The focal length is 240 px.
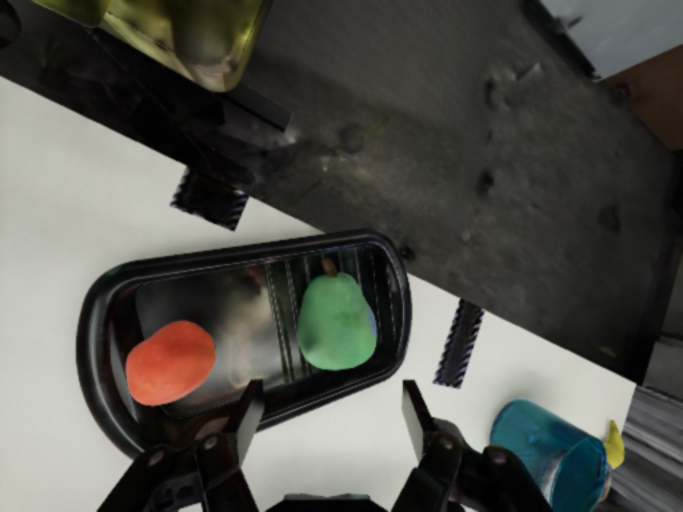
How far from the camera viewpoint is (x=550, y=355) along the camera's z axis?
1.263 feet

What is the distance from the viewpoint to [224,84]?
174 mm

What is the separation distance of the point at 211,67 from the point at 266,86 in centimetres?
92.9

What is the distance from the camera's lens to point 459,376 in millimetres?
314

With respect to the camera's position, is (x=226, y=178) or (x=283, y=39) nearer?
(x=226, y=178)

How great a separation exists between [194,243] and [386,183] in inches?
40.79

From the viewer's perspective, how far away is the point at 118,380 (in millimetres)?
163

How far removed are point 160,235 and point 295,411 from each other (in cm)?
18.1

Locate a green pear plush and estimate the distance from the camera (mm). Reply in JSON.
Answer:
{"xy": [338, 315], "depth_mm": 193}

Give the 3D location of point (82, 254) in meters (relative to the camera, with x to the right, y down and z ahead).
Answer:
(-0.185, -0.001, 0.170)

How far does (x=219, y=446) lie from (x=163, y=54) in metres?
0.23

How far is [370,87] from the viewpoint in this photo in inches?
41.51

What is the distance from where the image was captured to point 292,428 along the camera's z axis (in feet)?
0.78

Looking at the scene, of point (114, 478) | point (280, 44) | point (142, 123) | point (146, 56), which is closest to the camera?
point (114, 478)

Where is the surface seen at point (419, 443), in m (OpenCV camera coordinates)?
(0.037, 0.089, 0.112)

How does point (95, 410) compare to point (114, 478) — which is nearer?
point (95, 410)

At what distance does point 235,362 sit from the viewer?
8.27 inches

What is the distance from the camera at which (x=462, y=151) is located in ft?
4.16

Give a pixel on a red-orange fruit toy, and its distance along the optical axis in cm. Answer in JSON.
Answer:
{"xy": [168, 368], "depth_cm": 14.6}
